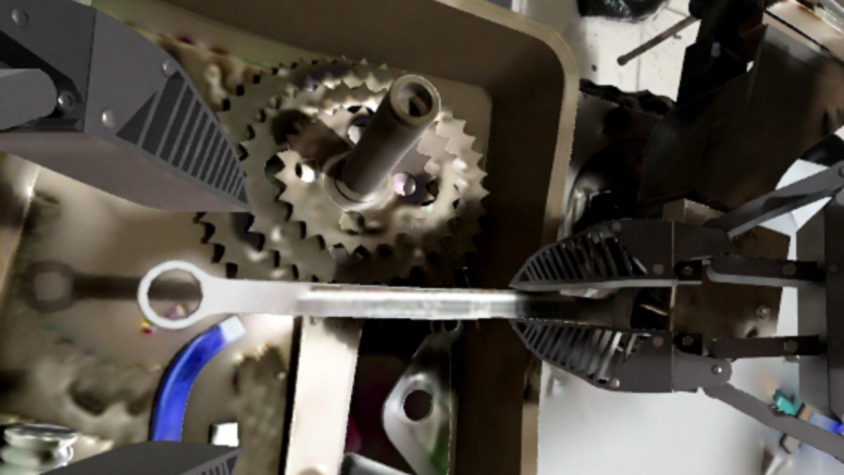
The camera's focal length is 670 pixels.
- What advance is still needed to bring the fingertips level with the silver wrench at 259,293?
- 48 mm
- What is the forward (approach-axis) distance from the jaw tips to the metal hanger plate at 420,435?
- 254 mm
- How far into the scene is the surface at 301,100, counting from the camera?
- 391 mm
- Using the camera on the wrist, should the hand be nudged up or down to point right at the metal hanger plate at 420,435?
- down
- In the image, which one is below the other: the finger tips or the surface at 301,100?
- the finger tips
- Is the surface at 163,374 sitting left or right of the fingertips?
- left
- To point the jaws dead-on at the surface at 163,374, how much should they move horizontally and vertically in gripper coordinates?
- left by 127 mm; down by 24 mm
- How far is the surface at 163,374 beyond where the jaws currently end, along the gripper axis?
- 175 mm
